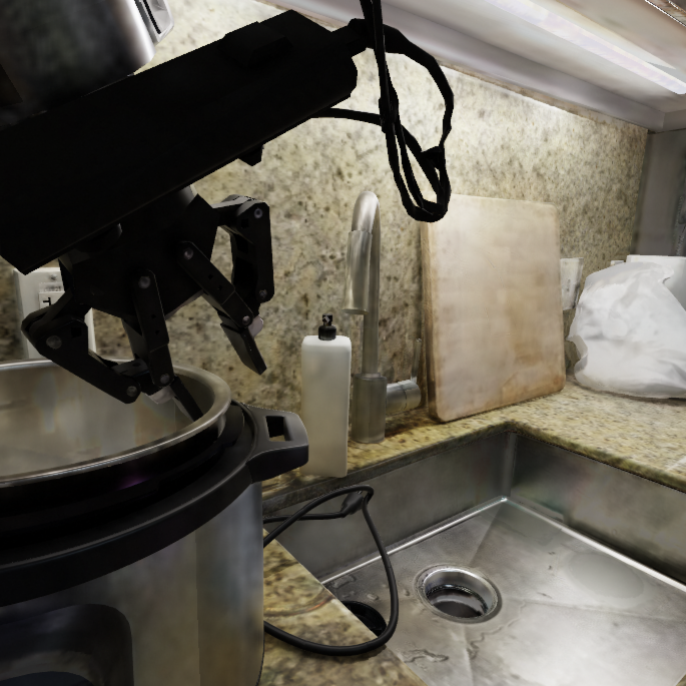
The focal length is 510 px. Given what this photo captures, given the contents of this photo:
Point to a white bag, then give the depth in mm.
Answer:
(623, 358), 1014 mm

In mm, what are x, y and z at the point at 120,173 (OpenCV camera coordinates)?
(-63, -48, 144)

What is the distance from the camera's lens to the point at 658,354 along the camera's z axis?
983 millimetres

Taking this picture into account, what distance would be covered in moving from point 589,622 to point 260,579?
0.53 meters

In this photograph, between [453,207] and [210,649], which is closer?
[210,649]

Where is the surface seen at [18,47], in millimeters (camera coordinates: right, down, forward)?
(-104, -94, 162)

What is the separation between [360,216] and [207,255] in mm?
316

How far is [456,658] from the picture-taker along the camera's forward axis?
1.851 ft

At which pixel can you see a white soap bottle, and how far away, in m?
[330,391], 0.629 m

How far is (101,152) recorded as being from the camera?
0.14m

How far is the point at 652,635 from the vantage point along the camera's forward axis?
60.7 centimetres

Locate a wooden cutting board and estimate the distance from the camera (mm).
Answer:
(502,245), 931 mm

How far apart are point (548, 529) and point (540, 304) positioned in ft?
1.38

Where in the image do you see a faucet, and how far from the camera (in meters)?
(383, 401), 0.755 meters

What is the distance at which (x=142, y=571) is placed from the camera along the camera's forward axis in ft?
0.65

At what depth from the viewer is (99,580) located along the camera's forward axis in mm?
186

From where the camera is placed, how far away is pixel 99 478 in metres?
0.21

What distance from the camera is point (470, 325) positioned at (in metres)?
0.88

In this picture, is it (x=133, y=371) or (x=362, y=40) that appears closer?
(x=362, y=40)

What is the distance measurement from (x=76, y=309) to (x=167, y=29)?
144 millimetres

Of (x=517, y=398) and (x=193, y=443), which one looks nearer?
(x=193, y=443)

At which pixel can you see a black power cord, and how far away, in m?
(352, 496), 0.602 m
